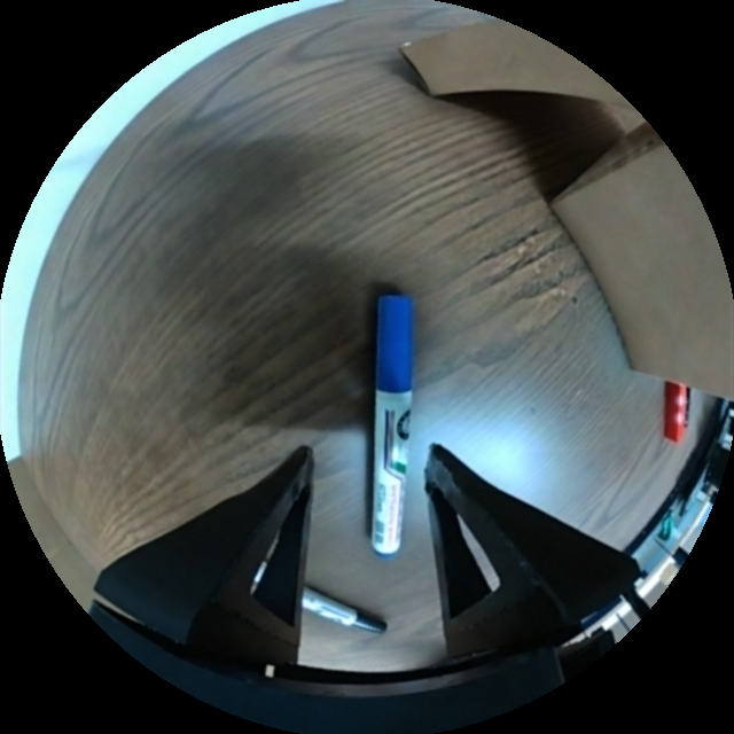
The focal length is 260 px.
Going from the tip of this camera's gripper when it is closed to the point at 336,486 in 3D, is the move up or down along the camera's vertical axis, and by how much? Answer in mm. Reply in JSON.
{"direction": "down", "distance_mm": 29}

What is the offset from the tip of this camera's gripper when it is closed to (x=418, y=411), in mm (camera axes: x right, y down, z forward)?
(23, -14, 26)

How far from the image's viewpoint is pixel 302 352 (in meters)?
0.114

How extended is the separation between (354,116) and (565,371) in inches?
7.33

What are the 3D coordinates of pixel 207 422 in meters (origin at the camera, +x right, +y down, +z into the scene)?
(-0.088, 0.031, 0.120)

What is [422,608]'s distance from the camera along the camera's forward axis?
0.150 metres

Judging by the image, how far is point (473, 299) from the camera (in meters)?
0.111

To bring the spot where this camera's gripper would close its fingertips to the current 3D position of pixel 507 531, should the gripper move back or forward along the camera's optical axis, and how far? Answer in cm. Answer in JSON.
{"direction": "back", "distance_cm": 5.7}

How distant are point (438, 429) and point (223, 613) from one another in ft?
0.377

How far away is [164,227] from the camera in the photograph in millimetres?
102

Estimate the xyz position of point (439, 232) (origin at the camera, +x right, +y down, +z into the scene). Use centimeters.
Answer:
(3.4, -6.3, 10.5)

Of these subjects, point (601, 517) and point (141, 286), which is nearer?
point (141, 286)

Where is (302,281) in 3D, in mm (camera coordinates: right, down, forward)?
(-29, -39, 109)

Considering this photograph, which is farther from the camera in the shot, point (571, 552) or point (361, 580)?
point (361, 580)

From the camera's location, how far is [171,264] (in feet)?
0.346

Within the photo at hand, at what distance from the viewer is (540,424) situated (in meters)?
0.121

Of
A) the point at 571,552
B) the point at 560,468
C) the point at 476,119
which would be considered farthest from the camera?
the point at 560,468

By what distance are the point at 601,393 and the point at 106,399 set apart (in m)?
0.348

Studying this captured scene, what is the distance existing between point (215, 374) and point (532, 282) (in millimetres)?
170

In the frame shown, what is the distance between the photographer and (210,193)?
0.100 meters

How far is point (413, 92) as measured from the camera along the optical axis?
0.291 feet

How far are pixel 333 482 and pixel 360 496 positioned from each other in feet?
0.056

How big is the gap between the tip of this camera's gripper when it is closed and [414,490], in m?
0.052

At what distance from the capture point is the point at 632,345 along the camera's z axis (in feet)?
0.340

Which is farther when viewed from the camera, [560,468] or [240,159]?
[560,468]

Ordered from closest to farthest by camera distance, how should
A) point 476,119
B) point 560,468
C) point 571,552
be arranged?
point 571,552 < point 476,119 < point 560,468

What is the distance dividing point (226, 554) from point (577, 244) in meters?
0.192
